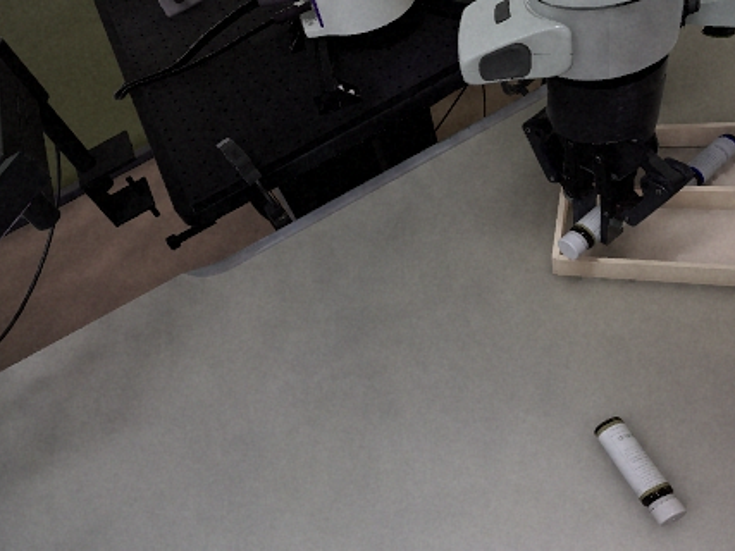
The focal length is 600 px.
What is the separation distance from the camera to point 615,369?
0.51 m

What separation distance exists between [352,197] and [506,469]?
14.77 inches

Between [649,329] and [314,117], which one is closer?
[649,329]

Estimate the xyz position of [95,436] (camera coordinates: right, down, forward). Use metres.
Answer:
(-0.282, 0.167, 0.614)

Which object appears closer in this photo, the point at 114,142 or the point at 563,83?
the point at 563,83

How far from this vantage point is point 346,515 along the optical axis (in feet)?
1.62

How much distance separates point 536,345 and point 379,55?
0.49 m

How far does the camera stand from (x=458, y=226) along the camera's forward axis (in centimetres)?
65.0

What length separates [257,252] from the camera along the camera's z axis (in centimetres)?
71.3

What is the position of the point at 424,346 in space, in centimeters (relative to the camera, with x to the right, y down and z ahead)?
(5.4, 6.8, 57.1)

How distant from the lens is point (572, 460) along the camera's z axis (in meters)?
0.47

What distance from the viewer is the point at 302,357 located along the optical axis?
602 mm

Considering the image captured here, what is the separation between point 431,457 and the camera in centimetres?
50.5

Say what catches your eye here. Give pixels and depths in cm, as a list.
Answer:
- white bottle (587, 229): 49.8 cm

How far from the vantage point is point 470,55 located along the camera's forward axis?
14.39 inches

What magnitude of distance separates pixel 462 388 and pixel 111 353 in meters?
0.41

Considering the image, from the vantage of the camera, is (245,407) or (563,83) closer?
(563,83)

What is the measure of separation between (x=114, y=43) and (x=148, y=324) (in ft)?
2.25
